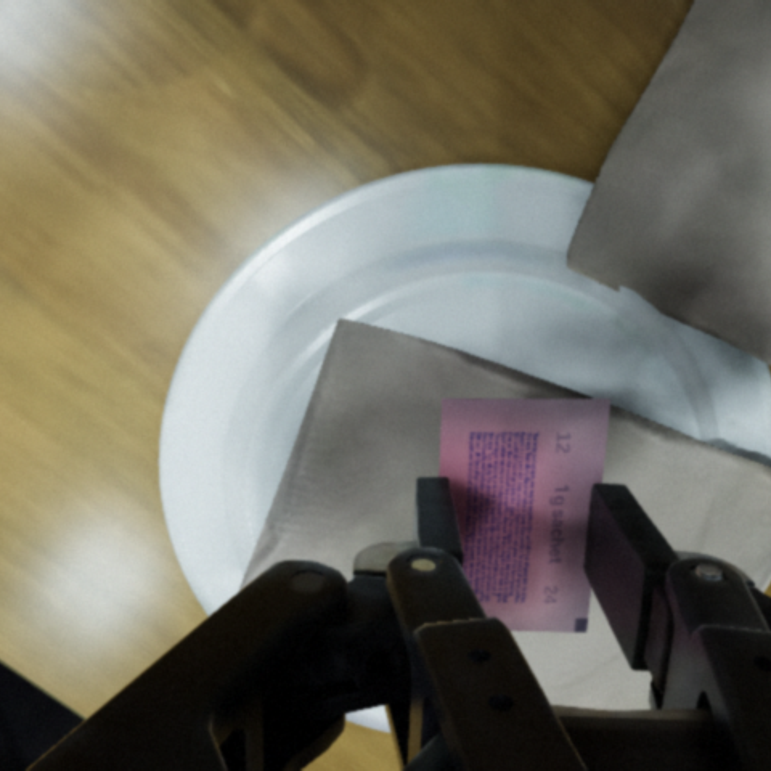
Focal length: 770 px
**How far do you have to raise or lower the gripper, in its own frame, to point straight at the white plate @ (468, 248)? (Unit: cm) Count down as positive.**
-5.3

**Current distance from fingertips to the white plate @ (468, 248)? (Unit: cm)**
7.9

